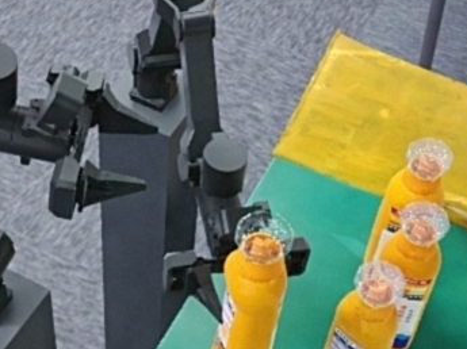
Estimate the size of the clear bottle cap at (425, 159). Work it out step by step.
Physical size ≈ 6.5 cm
Opposite edges: (409, 168), (449, 148)
Apparent size = √((449 - 409)² + (168 - 148)²) = 45 px
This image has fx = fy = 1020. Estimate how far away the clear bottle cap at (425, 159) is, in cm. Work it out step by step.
Distance from the camera = focal length · physical size / apparent size = 1020 · 6.5 / 45 = 147.3 cm
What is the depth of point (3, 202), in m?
2.673
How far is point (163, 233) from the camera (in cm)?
190.1
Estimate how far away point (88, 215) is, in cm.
266.0
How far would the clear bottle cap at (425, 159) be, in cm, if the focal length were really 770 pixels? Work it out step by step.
Distance from the camera = focal length · physical size / apparent size = 770 · 6.5 / 45 = 111.2 cm
